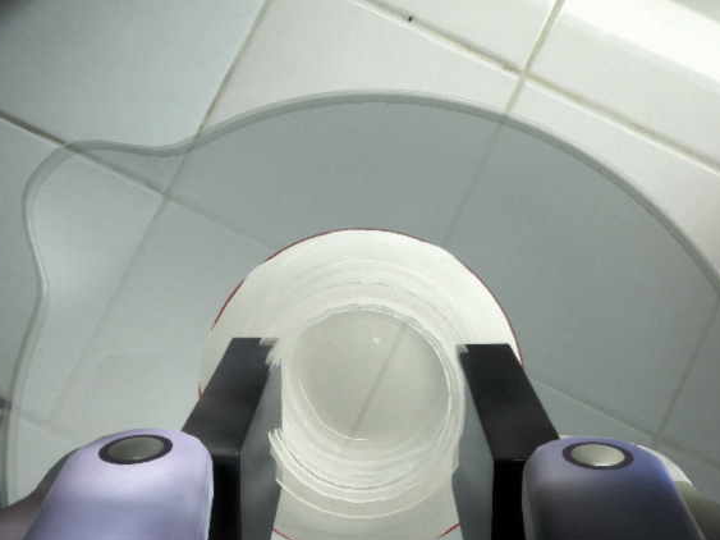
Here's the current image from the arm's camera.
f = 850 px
Seen from the camera, which is farther off, the surface at <127, 447> or the surface at <261, 531>? The surface at <261, 531>.
Depth reading at the surface at <615, 131>, in cm? Approx. 35.3 cm.
What's the range from the camera to the surface at <426, 35>, in cm? Approx. 35.8 cm.
Does the surface at <86, 447> lie beyond 3 cm of the camera? Yes.
Tell me how far into the scene the surface at <211, 452> sits, measured from the camera. Report lengths in cm. Approx. 7.8 cm.
So how far away from us is the surface at <480, 457> in this picture, in cm? Approx. 8.9 cm.
